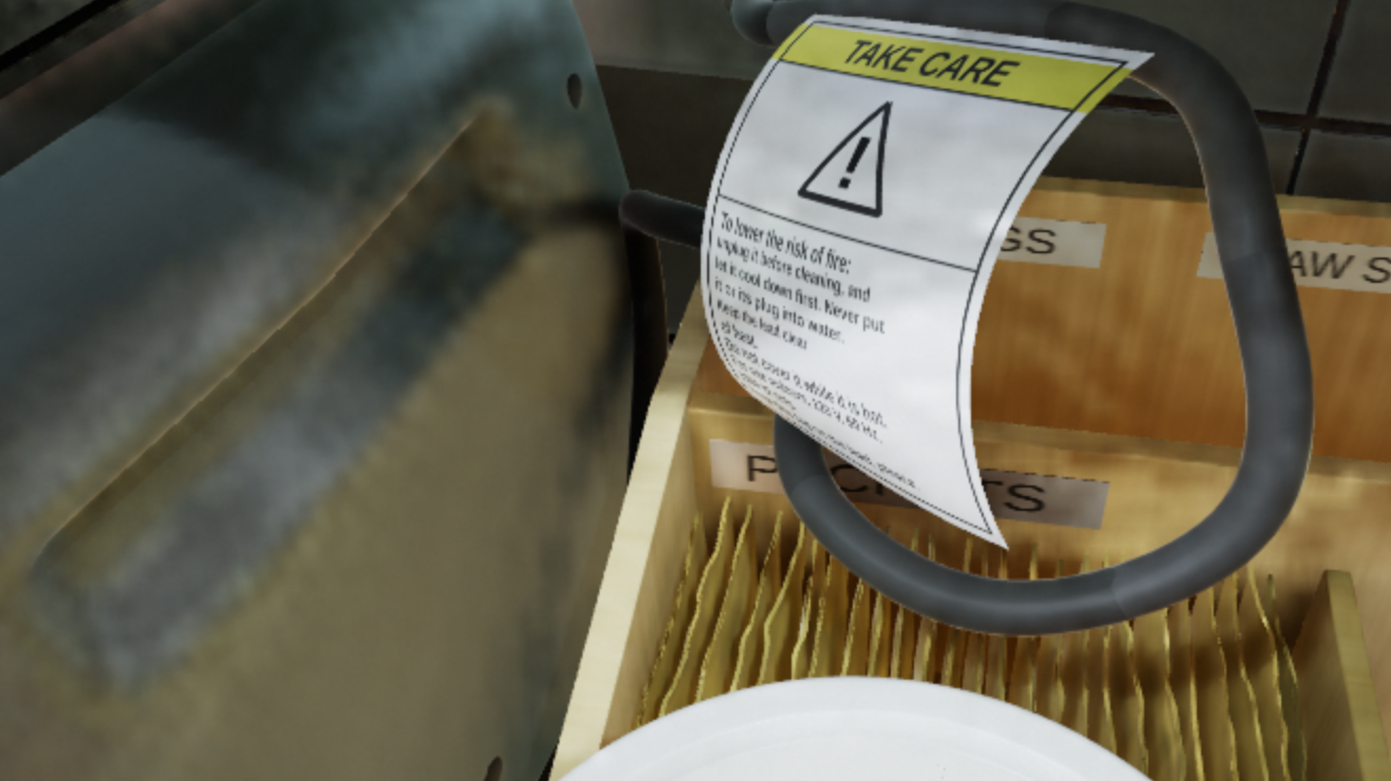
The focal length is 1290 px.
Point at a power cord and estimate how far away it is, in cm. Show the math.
Location: (830, 174)
Edges: (709, 200), (1314, 419)
Size in the image = √((1314 - 709)² + (419 - 200)²) = 643 px
Physical size ≈ 9.3 cm
Distance = focal length · physical size / size in the image = 1290 · 9.3 / 643 = 18.7 cm
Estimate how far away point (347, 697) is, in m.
0.205
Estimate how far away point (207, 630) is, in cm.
17.3
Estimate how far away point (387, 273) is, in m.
0.211
